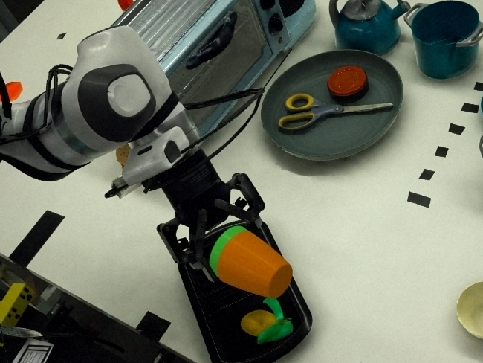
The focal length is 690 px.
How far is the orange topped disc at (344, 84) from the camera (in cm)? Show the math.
Actual size ~ 7.2 cm
Opposite edges: (327, 89), (367, 79)
Size in the image = sqrt((367 - 327)**2 + (89 - 79)**2) = 41 px
Depth = focal length * actual size / size in the image = 690 * 7.2 / 41 = 121.2 cm
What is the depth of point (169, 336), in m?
1.033
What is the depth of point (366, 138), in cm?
114.9
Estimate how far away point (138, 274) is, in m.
1.117
